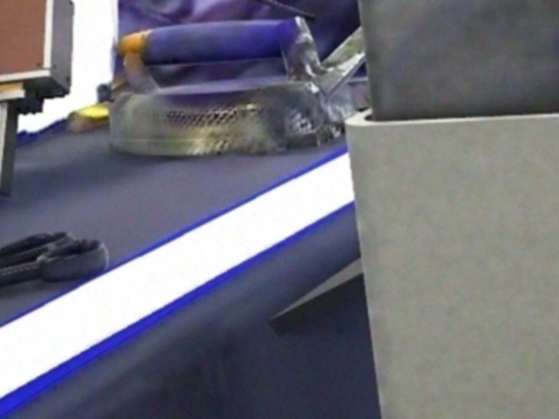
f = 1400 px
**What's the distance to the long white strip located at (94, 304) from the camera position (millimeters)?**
Approximately 778 millimeters

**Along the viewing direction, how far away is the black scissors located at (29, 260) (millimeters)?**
Approximately 880 millimeters

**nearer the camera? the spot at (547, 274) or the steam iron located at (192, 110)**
The spot at (547, 274)

